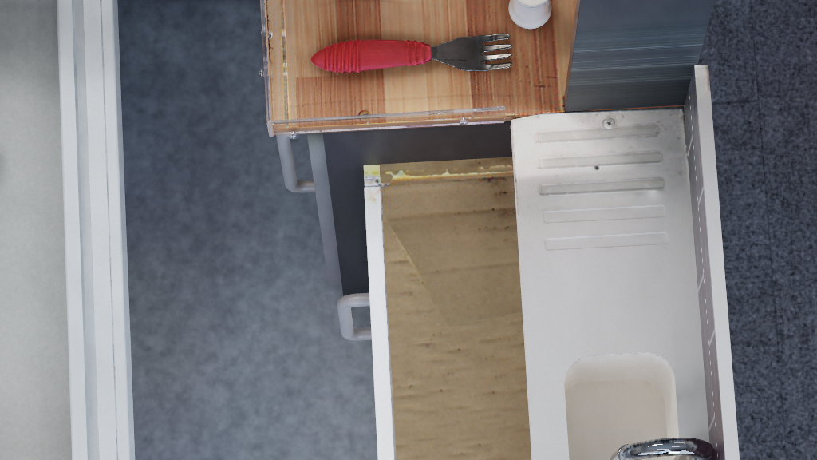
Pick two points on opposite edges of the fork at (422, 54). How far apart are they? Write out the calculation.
True size ≈ 12.1 cm
Edge pixels: (311, 59), (484, 52)
Apparent size = √((484 − 311)² + (59 − 52)²) = 173 px
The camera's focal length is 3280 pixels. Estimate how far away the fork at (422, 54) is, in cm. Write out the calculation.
Depth = focal length × true size ÷ apparent size = 3280 × 12.1 ÷ 173 = 229.4 cm
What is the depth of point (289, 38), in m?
2.309
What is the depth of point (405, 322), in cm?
238.3
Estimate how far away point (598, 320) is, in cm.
225.8
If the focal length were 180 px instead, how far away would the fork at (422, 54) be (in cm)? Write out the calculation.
Depth = focal length × true size ÷ apparent size = 180 × 12.1 ÷ 173 = 12.6 cm
